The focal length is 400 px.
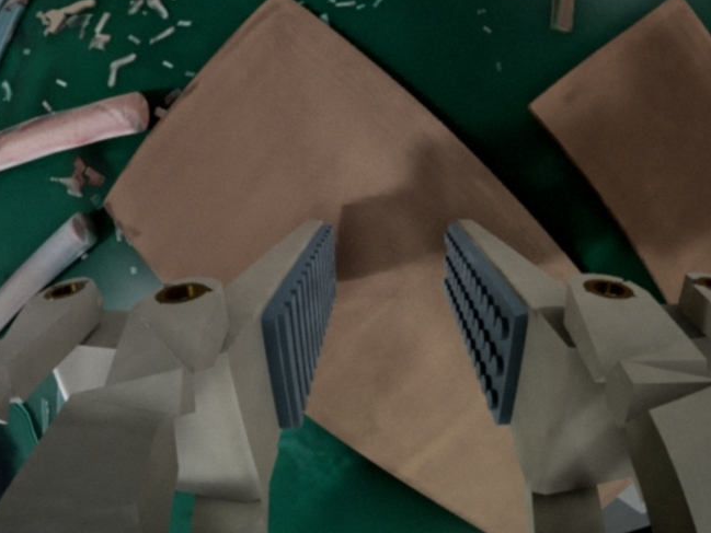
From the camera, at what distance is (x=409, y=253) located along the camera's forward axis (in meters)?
0.111

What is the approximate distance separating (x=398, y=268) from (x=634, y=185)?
84 mm

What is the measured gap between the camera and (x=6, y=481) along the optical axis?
13.0 cm

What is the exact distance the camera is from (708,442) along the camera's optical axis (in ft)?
0.048

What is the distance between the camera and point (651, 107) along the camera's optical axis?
10.2cm

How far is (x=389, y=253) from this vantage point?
0.112 m

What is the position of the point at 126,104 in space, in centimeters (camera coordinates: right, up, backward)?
(-7.3, 5.0, -10.5)

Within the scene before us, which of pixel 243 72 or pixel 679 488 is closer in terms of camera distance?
pixel 679 488

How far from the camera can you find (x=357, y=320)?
0.115 meters

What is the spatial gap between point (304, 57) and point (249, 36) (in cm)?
2.1

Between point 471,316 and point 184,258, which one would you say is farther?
point 184,258

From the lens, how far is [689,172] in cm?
10.3

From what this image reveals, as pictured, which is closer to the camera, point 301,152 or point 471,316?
point 471,316

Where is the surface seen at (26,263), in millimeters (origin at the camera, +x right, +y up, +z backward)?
(-127, 2, -118)

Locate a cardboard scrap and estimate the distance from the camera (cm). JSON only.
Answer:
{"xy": [560, 18], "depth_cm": 10.2}

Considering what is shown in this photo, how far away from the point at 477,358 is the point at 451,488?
0.090 meters

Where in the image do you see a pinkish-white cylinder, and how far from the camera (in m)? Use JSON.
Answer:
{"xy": [80, 119], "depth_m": 0.108}

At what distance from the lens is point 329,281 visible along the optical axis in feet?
0.304

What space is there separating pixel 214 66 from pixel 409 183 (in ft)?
0.239
